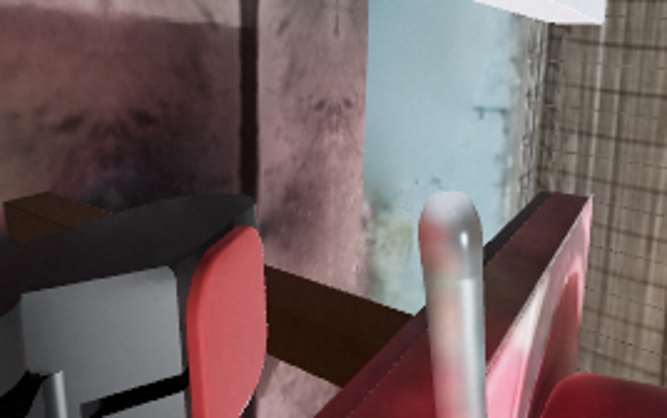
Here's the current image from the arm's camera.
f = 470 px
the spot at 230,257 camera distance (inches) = 3.8
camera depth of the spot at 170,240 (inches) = 3.7
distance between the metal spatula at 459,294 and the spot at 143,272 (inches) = 2.3
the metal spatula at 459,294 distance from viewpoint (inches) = 4.1
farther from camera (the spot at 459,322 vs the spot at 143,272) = spot at 459,322
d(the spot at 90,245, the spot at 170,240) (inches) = 0.5
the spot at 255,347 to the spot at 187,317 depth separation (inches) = 1.0
